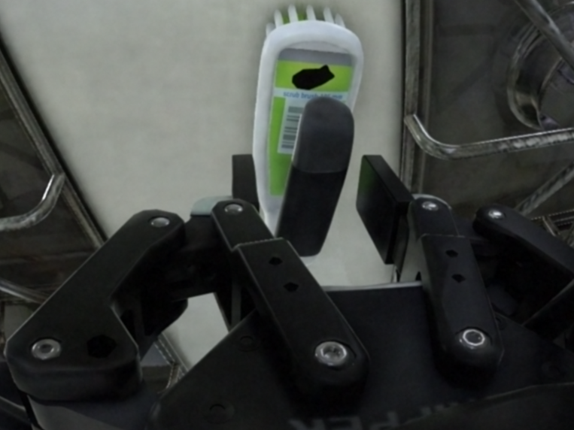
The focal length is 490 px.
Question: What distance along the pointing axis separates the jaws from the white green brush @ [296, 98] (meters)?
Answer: It's 0.025 meters.

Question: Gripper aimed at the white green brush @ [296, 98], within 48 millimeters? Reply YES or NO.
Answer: YES.

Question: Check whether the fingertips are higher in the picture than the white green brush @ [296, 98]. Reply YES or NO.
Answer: NO.

